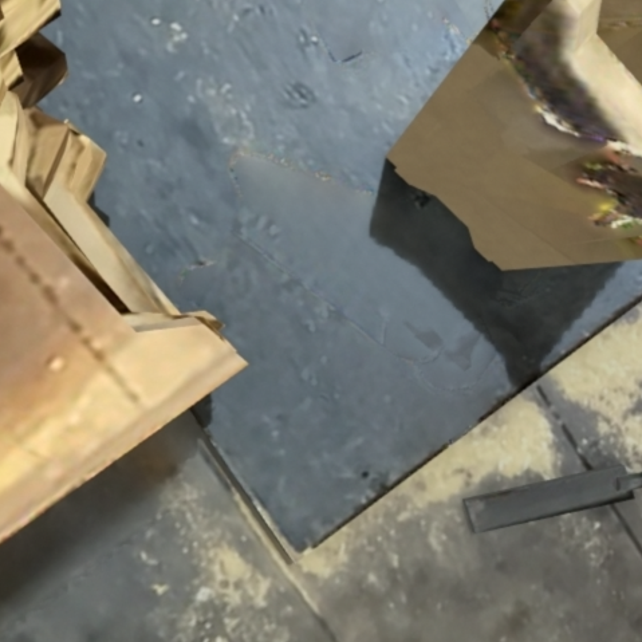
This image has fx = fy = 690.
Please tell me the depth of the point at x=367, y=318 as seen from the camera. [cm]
Around 37.4 cm.
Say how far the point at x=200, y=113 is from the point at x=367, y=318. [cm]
Around 13.5 cm.
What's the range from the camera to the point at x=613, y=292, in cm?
Around 41.6 cm.
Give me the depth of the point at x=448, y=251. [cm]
Around 38.9 cm.
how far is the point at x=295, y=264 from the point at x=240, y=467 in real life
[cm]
Around 10.8 cm.
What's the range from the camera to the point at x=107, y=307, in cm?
Around 15.1 cm.
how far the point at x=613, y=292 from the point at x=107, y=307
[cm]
Around 33.7 cm.
